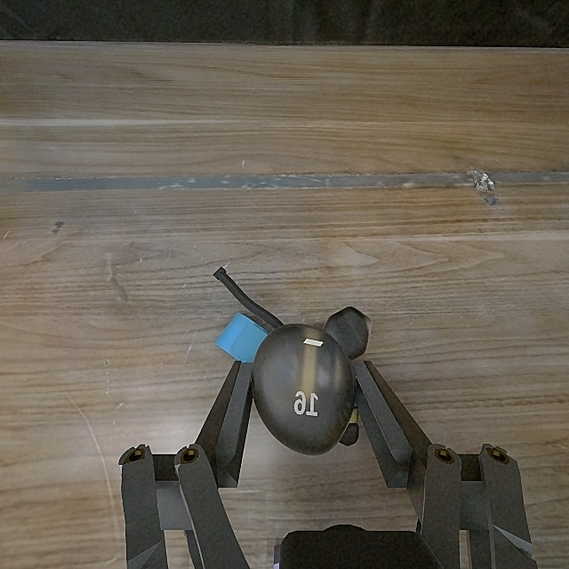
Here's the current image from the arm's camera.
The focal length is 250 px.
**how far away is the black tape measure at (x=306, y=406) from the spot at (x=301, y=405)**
2 millimeters

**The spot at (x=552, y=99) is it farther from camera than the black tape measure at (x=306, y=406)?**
Yes

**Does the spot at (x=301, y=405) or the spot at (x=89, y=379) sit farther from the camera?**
The spot at (x=89, y=379)

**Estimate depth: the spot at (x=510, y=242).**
266 millimeters

